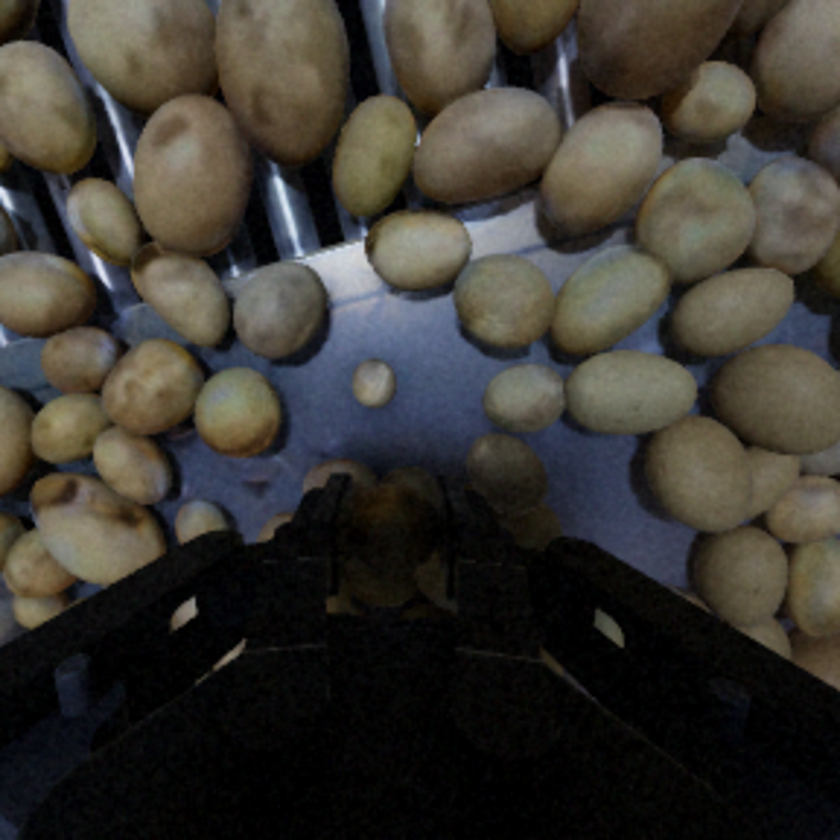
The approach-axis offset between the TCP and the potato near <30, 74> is 4.8 cm.
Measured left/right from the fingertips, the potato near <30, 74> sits 13.1 cm left.
